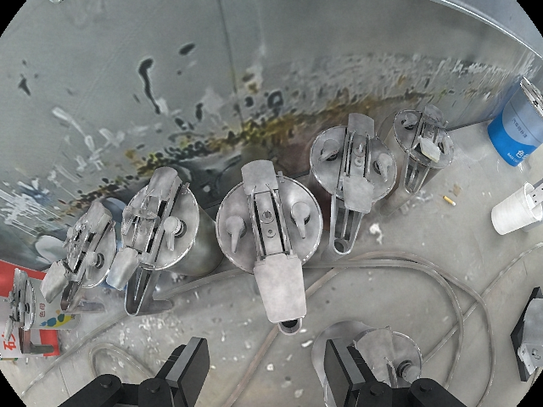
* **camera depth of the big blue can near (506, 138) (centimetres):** 35.4
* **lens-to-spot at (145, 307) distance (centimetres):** 20.7
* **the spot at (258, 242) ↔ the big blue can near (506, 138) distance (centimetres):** 75.6
